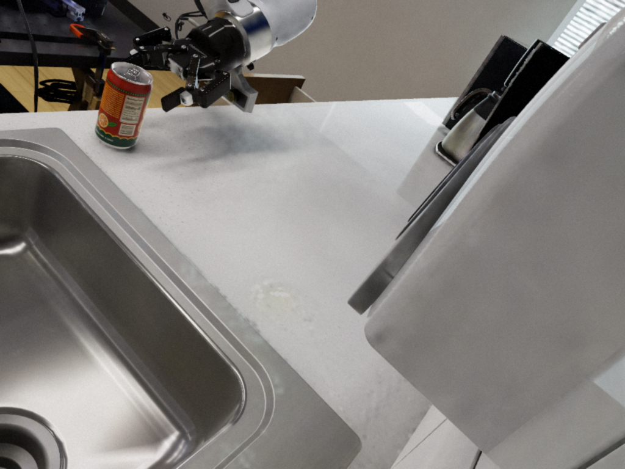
Measured from the camera, the surface at (245, 147) sits behind the surface at (524, 395) by 24.5 inches.
Judging by eye, the red can @ (135, 90) is 24.1 inches from the camera.
The surface at (295, 29) is at a depth of 30.4 inches.
From the camera's viewpoint, the farther of the surface at (39, 319) and the surface at (448, 387) is the surface at (39, 319).
From where the picture was taken, the surface at (215, 264) is about 22.6 inches away.
The image puts the surface at (488, 105) at a depth of 49.7 inches.
